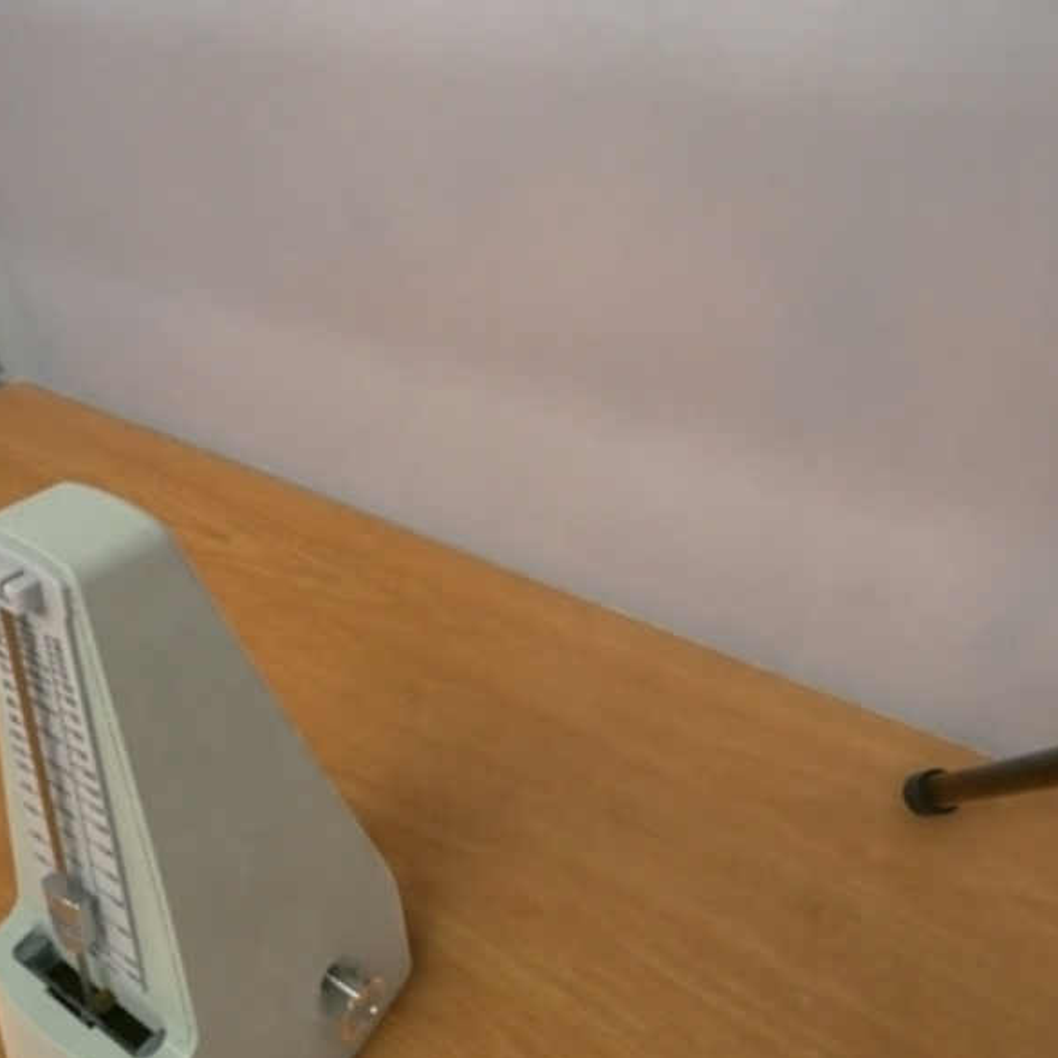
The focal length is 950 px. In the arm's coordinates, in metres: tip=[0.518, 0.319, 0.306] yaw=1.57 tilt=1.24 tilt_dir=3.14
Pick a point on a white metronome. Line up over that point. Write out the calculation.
White metronome: pixel (170, 957)
Where the gripper would land: below the picture
Gap right in the picture ≈ -0.087 m
Gap up in the picture ≈ 0.096 m
Picture right, in the arm's axes = (cos(yaw), sin(yaw)) = (cos(1.57), sin(1.57)) = (0.001, 1.000)
Picture up, in the arm's axes = (-sin(yaw), cos(yaw)) = (-1.000, 0.001)
Move = gap right · picture right + gap up · picture up = -0.087 · (0.001, 1.000) + 0.096 · (-1.000, 0.001) = (-0.096, -0.087) m
Target = tip + move = (0.518, 0.319) + (-0.096, -0.087) = (0.422, 0.232) m
Length of the move = √((-0.096)² + (-0.087)²) = 0.130 m
Lined up before moving (within 0.02 m)? 0.130 ≥ 0.02, so no
